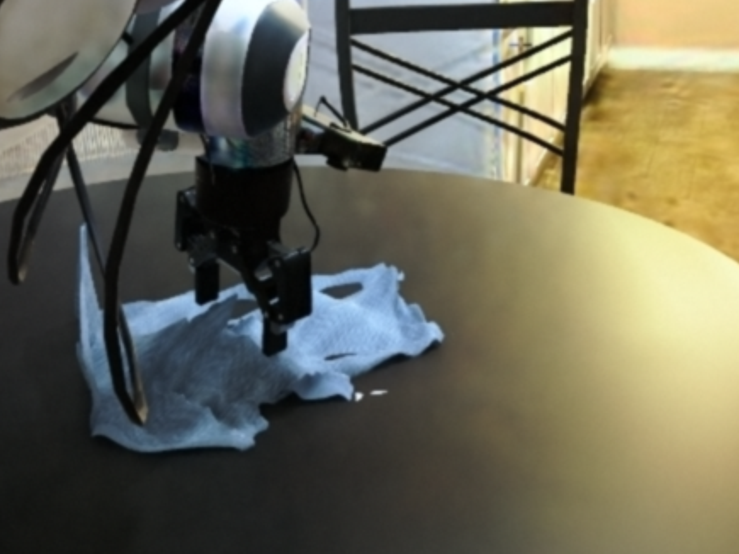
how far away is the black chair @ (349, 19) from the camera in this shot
192.3 centimetres.

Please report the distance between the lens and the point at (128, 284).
112.4 centimetres.

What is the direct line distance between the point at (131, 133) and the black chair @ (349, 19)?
118.2 centimetres.

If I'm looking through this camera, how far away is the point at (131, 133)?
80.3 centimetres.

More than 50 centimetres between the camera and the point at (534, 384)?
Yes.

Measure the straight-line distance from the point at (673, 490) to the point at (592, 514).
6.5 centimetres.

